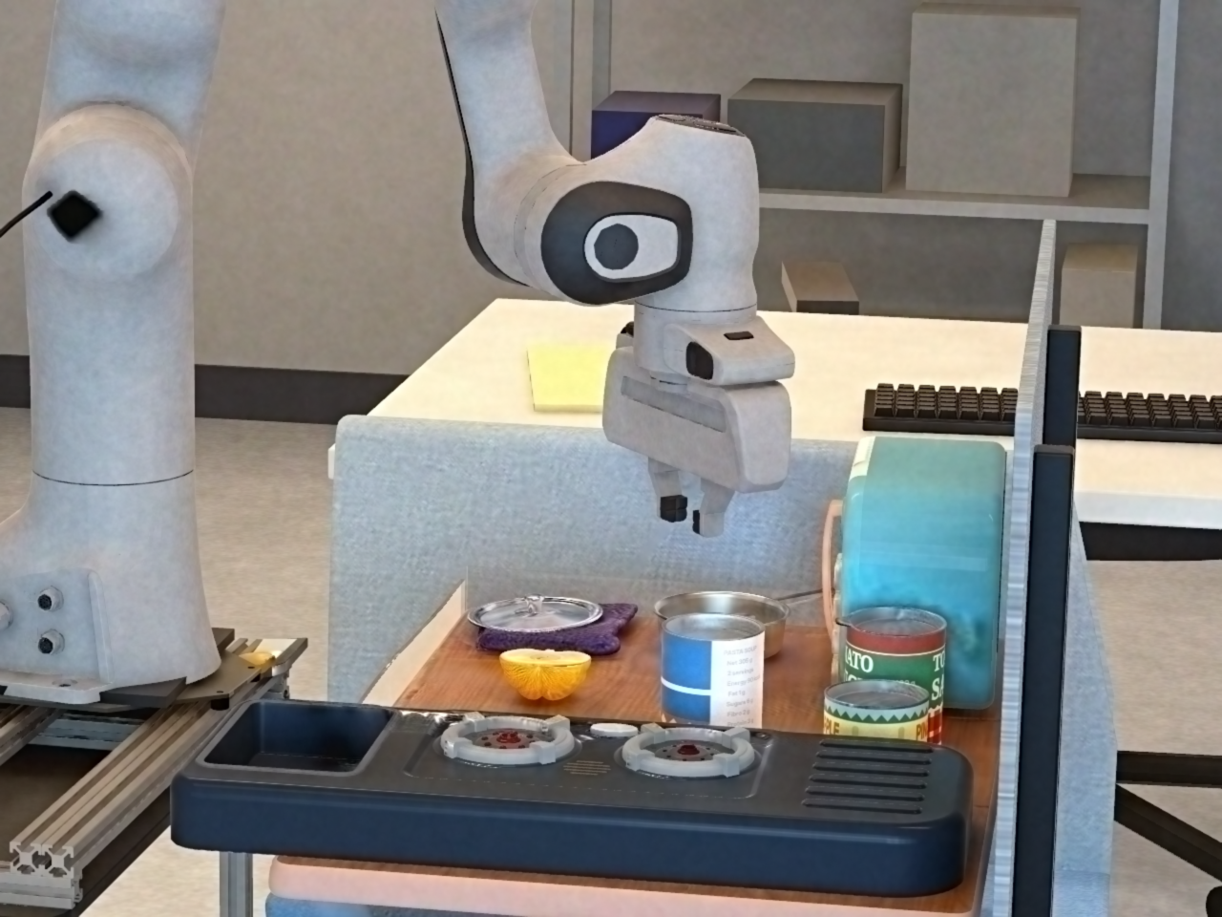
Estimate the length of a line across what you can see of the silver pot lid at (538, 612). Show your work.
Actual size ≈ 9.9 cm
Edge pixels: (468, 612), (602, 612)
Size in the image = 602 - 468 = 134 px
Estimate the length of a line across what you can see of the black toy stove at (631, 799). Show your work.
Actual size ≈ 47.0 cm
Edge pixels: (179, 768), (971, 823)
Size in the image = √((971 - 179)² + (823 - 768)²) = 794 px
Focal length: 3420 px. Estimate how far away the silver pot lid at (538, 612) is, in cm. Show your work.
Depth = focal length · actual size / size in the image = 3420 · 9.9 / 134 = 252.7 cm
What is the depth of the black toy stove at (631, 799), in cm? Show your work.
Depth = focal length · actual size / size in the image = 3420 · 47.0 / 794 = 202.4 cm
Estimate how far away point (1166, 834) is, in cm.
390.7
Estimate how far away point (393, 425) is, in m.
2.662
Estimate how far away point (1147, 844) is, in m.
4.155
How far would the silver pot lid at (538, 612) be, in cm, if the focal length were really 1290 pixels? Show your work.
Depth = focal length · actual size / size in the image = 1290 · 9.9 / 134 = 95.3 cm
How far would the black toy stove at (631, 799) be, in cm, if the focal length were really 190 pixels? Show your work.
Depth = focal length · actual size / size in the image = 190 · 47.0 / 794 = 11.2 cm
